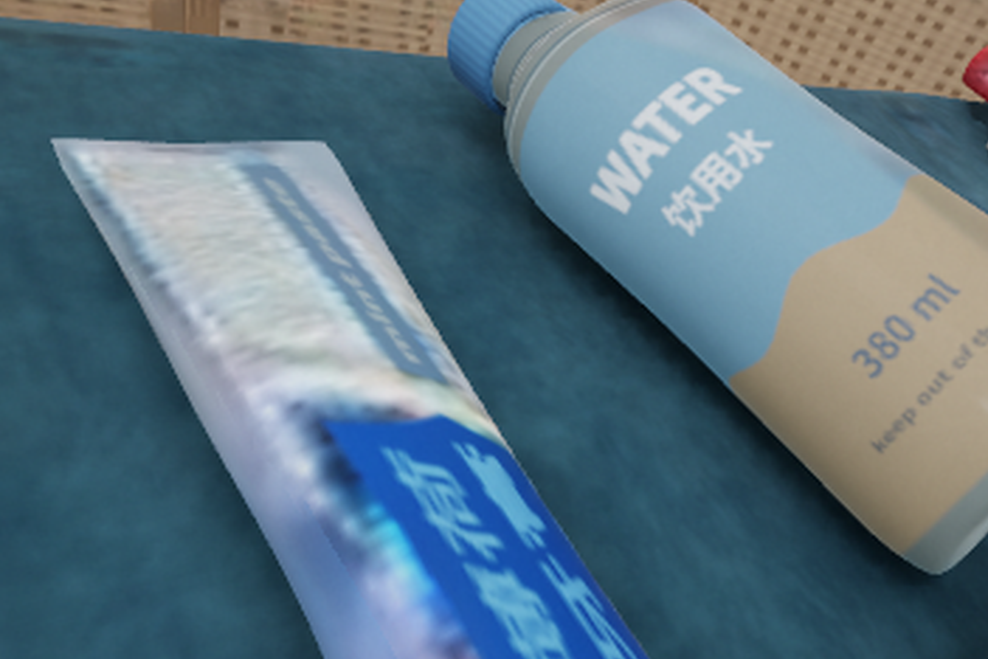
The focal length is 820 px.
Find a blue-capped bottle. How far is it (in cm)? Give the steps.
Pixel: (665, 153)
Edge pixels: (688, 346), (883, 146)
Apparent size = √((883 − 688)² + (346 − 146)²) = 279 px
Actual size ≈ 5.4 cm
Distance from the camera = focal length × actual size ÷ apparent size = 820 × 5.4 ÷ 279 = 15.9 cm
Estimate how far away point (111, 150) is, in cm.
17.1
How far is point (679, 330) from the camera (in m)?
0.170
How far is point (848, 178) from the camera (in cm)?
15.0
